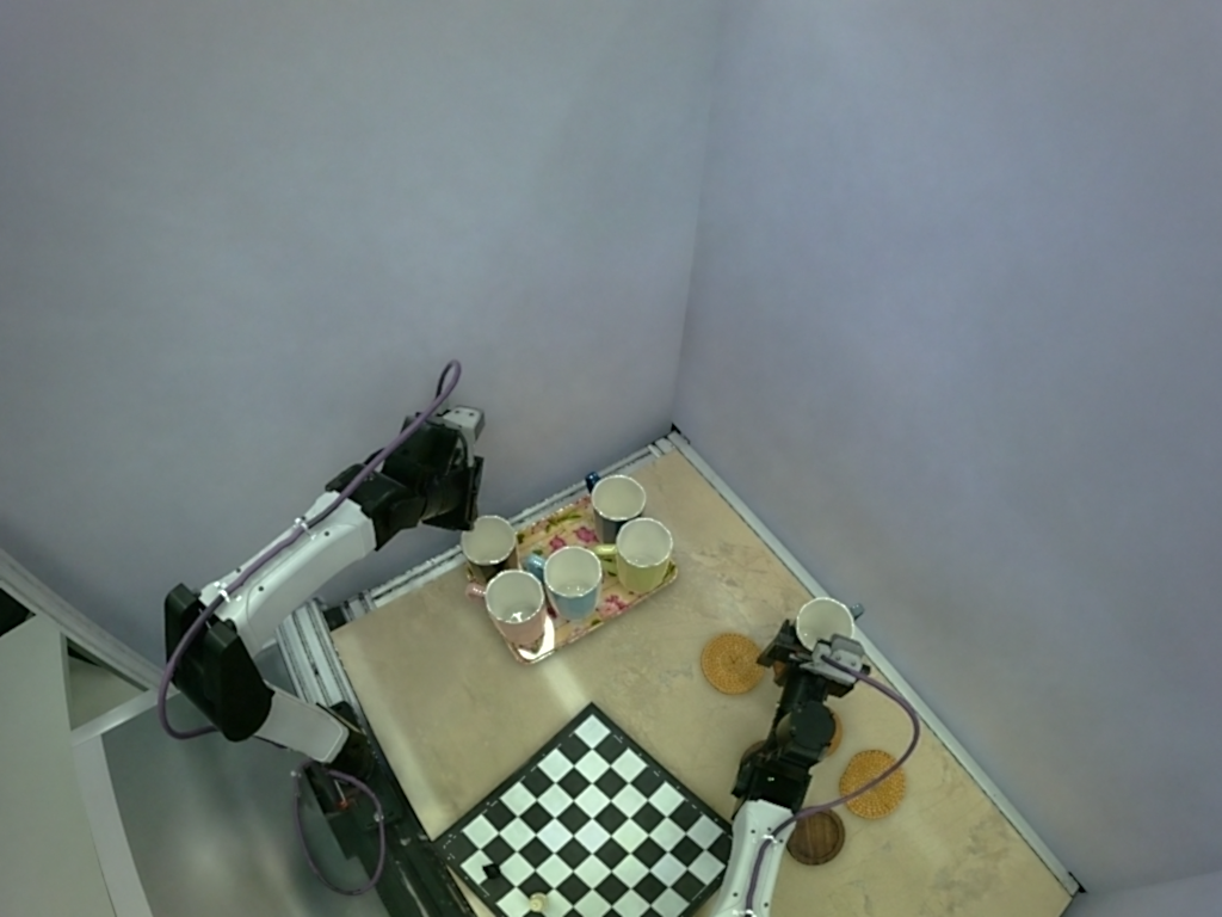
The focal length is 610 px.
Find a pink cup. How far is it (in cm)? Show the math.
Position in the image: (513, 620)
Opposite edges: (492, 620), (537, 579)
Span in the image = √((537 − 492)² + (620 − 579)²) = 61 px
Actual span ≈ 8.6 cm
Depth = focal length × actual span ÷ span in the image = 610 × 8.6 ÷ 61 = 86.0 cm
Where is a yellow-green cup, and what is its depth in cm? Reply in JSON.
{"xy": [634, 548], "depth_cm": 95.9}
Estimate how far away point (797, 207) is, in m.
0.668
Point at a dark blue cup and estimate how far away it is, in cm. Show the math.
Position in the image: (609, 506)
Opposite edges: (592, 510), (646, 498)
Span in the image = √((646 − 592)² + (510 − 498)²) = 55 px
Actual span ≈ 8.6 cm
Depth = focal length × actual span ÷ span in the image = 610 × 8.6 ÷ 55 = 95.4 cm
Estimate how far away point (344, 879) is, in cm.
65.0
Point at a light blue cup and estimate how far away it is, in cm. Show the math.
Position in the image: (572, 576)
Opposite edges: (554, 552), (594, 608)
Span in the image = √((594 − 554)² + (608 − 552)²) = 69 px
Actual span ≈ 10.5 cm
Depth = focal length × actual span ÷ span in the image = 610 × 10.5 ÷ 69 = 92.8 cm
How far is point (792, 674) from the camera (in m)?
0.714
